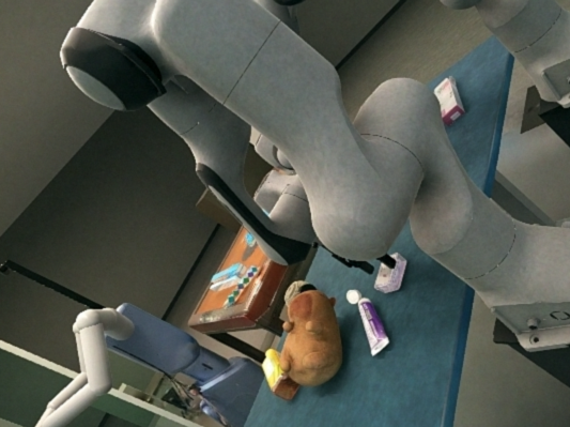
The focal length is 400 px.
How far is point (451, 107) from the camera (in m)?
1.138
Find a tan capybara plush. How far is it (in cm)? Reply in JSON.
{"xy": [299, 359], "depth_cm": 88.6}
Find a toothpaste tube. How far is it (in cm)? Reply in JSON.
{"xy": [373, 336], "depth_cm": 85.0}
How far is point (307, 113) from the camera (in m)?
0.420
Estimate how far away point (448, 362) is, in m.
0.683
